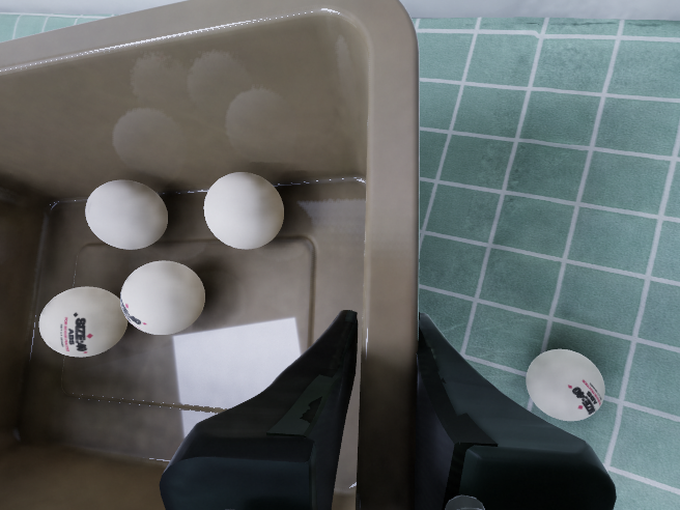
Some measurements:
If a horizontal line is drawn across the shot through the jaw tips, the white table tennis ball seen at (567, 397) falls below it.
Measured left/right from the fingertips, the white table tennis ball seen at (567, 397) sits 9.8 centimetres right.
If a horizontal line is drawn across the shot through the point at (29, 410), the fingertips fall above it.
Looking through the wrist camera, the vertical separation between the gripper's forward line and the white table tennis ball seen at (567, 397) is 7.1 centimetres down.
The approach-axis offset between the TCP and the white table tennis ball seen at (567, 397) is 5.0 centimetres.
